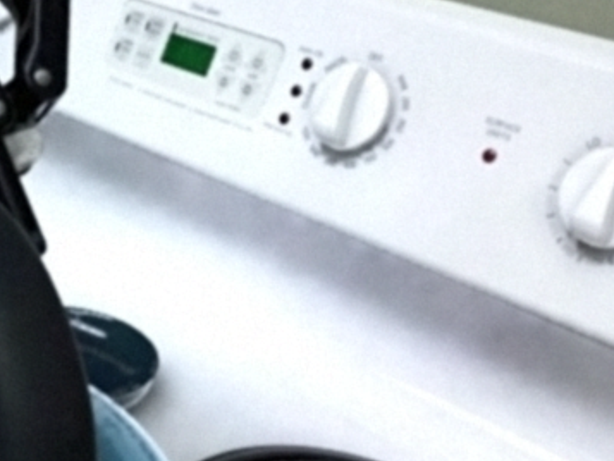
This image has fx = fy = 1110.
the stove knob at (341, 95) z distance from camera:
66 cm
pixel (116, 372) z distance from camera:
69 cm
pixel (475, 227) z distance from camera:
64 cm
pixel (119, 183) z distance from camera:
87 cm
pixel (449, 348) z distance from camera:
72 cm
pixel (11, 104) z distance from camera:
33 cm
